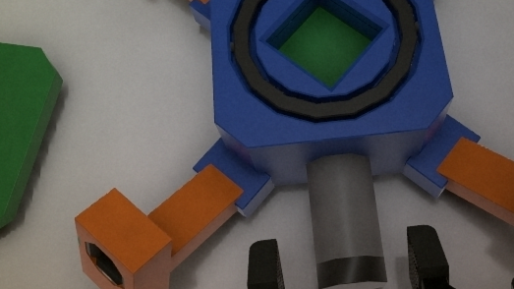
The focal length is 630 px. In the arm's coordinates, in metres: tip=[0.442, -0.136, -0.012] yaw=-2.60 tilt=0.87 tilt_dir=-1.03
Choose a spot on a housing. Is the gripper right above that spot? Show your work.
Housing: pixel (425, 126)
Where the gripper would land: (343, 264)
Gap right in the image: about 0.027 m
Gap up in the image: about 0.030 m
Image right, in the arm's axes = (cos(yaw), sin(yaw)) = (cos(-2.60), sin(-2.60)) = (-0.857, -0.516)
Image up, in the arm's axes = (-sin(yaw), cos(yaw)) = (0.516, -0.857)
Move = gap right * image right + gap up * image up = 0.027 * (-0.857, -0.516) + 0.030 * (0.516, -0.857) = (-0.008, -0.040) m
New position = tip + move = (0.442, -0.136) + (-0.008, -0.040) = (0.434, -0.176) m
Length of the move = sqrt((-0.008)^2 + (-0.040)^2) = 0.041 m
Lined up (within 0.02 m)? 0.041 >= 0.02, so no
